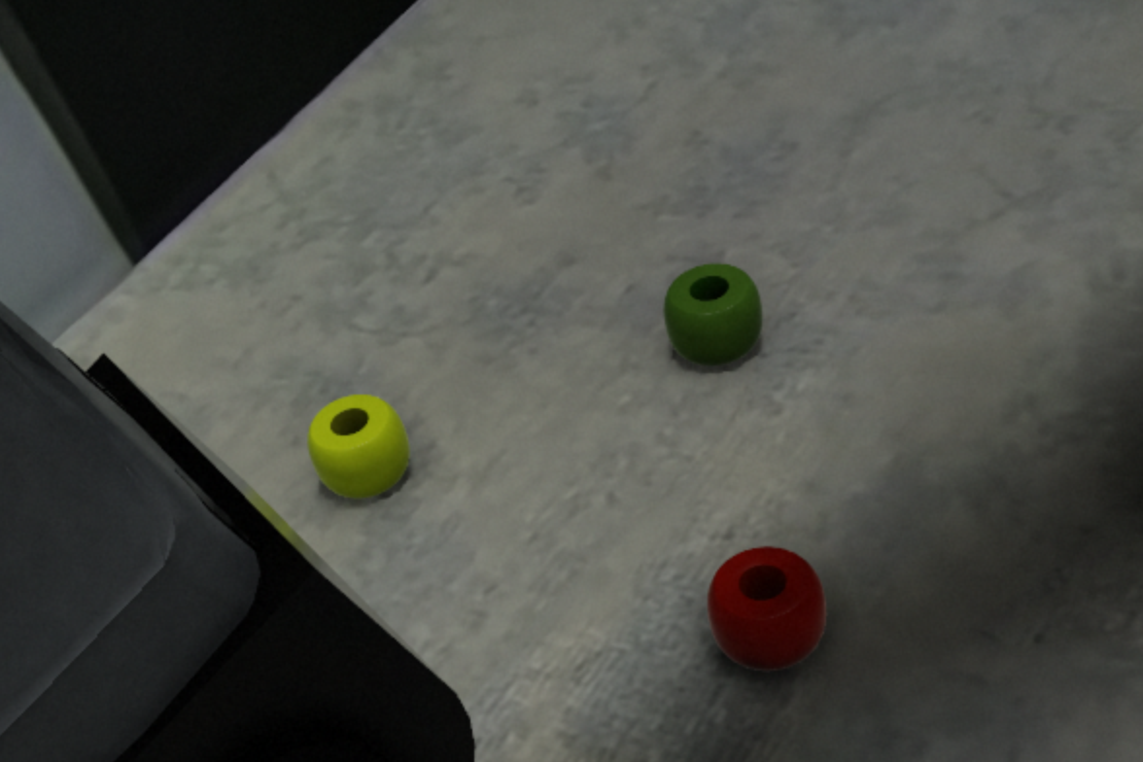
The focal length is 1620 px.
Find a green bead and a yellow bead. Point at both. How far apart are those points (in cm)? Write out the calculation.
Green bead: pixel (720, 310), depth ≈ 46.2 cm
Yellow bead: pixel (341, 455), depth ≈ 45.7 cm
Offset across the image ≈ 11.5 cm
Depth offset = 46.2 - 45.7 = 0.5 cm
Distance = sqrt(offset across the image^2 + depth offset^2) = sqrt(11.5^2 + 0.5^2) = 11.5 cm
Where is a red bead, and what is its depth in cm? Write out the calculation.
Location: (776, 615)
Edges: (766, 546), (766, 670)
Apparent span = 670 - 546 = 124 px
Real span ≈ 3.0 cm
Depth = focal length * real span / apparent span = 1620 * 3.0 / 124 = 39.2 cm
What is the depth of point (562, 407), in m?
0.48
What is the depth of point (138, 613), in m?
0.20
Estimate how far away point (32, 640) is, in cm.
19.3
